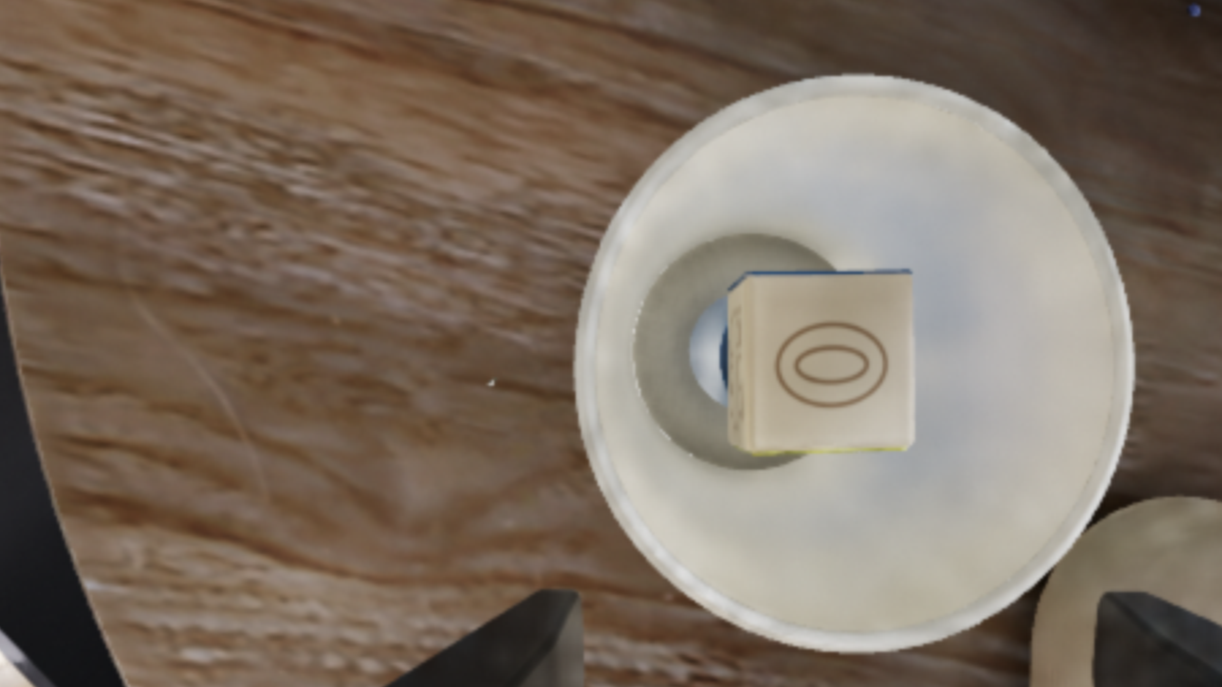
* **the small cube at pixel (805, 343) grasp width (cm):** 3
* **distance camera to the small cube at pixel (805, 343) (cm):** 18
